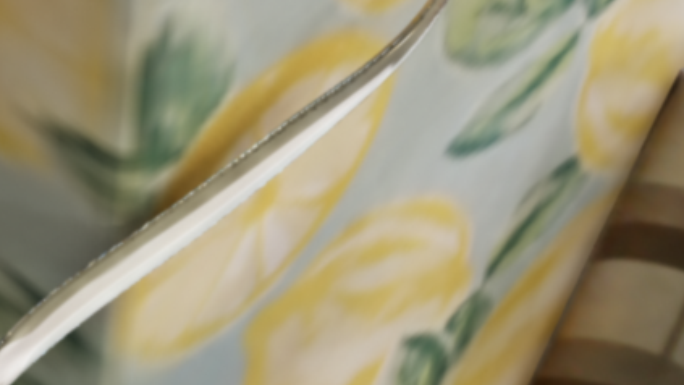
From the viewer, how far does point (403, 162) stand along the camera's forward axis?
3.379 ft

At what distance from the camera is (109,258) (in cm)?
94.7

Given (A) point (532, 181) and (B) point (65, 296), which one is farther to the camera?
(A) point (532, 181)

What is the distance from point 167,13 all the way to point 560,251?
0.23 metres

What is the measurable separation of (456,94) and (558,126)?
0.06 metres

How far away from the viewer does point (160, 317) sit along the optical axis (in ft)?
3.23

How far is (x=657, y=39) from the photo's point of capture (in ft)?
3.59

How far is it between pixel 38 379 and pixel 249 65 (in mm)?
94

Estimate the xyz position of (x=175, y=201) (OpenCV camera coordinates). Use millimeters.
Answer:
(-33, 2, 958)

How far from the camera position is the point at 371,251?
104.4 centimetres

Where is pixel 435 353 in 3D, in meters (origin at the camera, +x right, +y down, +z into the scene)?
(0.021, 0.036, 1.104)

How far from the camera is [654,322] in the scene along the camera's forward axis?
1130 mm

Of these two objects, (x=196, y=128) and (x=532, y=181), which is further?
(x=532, y=181)

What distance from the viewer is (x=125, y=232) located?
3.127 feet

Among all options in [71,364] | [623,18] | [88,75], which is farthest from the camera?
[623,18]

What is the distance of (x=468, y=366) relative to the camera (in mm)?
1123

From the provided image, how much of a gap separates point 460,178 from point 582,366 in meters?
0.10
